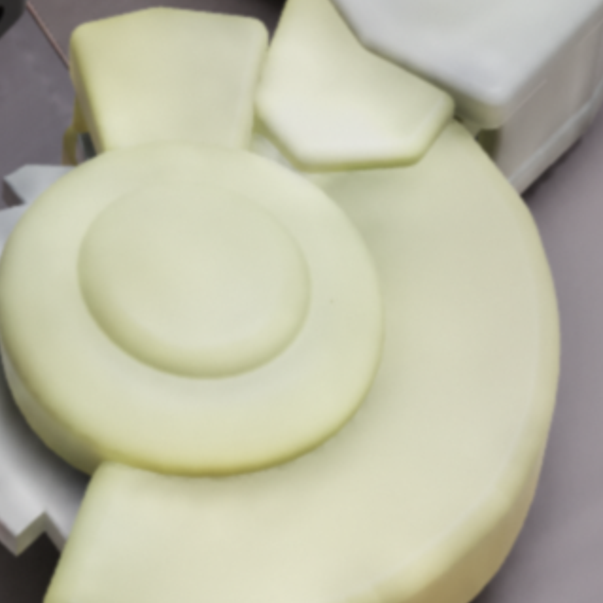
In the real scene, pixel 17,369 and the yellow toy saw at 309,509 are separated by 1.6 inches, point to point.
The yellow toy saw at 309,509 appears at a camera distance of 17.3 inches.
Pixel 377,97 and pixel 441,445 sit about 1.9 inches from each other.
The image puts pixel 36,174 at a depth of 18.6 inches.
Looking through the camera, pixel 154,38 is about 18.5 inches away.
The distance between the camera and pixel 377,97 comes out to 18.4 inches.
